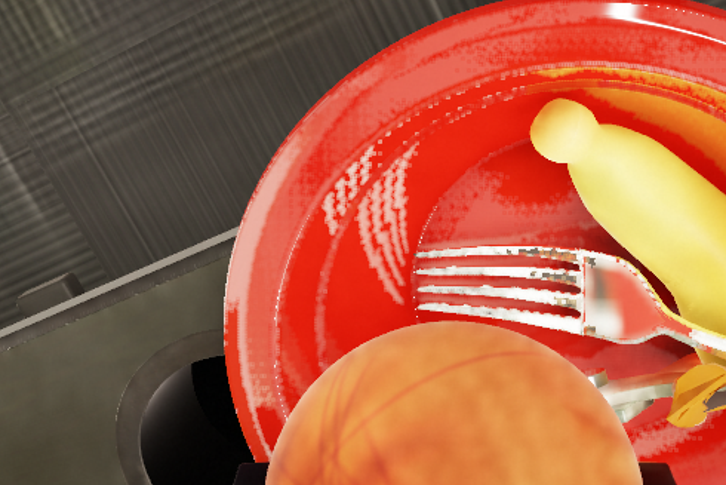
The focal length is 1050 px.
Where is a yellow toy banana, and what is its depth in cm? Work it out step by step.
Position in the image: (654, 220)
Endpoints: (630, 253), (710, 182)
Size in the image = √((710 − 630)² + (253 − 182)²) = 107 px
Real size ≈ 2.6 cm
Distance from the camera = focal length × real size ÷ size in the image = 1050 × 2.6 ÷ 107 = 25.5 cm
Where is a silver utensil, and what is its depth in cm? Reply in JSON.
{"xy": [639, 309], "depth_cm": 27.0}
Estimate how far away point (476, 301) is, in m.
0.30
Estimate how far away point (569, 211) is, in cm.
28.7
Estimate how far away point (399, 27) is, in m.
1.01
